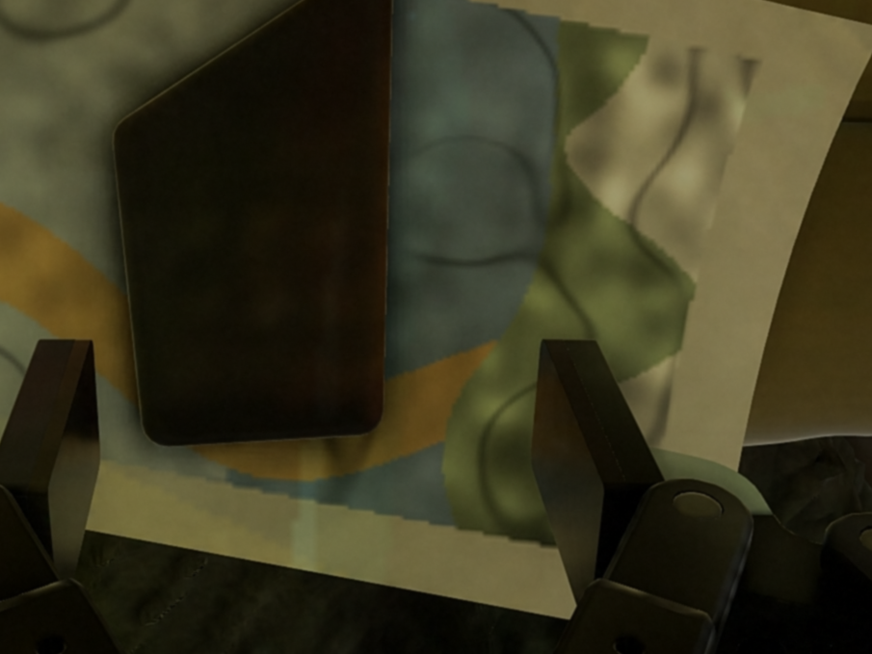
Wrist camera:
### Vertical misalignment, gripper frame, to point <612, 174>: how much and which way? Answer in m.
Up: 0.008 meters

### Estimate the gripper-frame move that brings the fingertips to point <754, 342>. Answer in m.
Right: 0.091 meters, then down: 0.026 meters, then forward: 0.058 meters

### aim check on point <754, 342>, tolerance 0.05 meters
No

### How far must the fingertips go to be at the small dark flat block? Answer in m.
Roughly 0.048 meters

